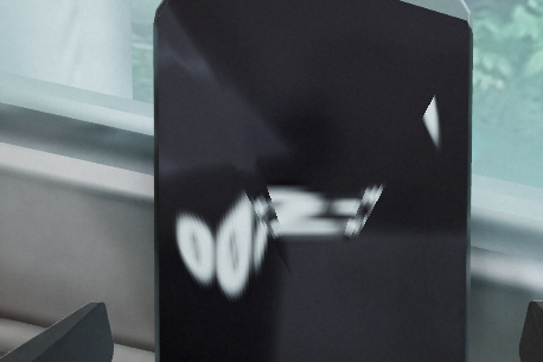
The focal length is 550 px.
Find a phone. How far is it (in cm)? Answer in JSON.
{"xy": [361, 216], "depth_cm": 12.3}
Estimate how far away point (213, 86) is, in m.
0.121
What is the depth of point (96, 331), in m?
0.109
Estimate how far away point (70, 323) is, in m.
0.101
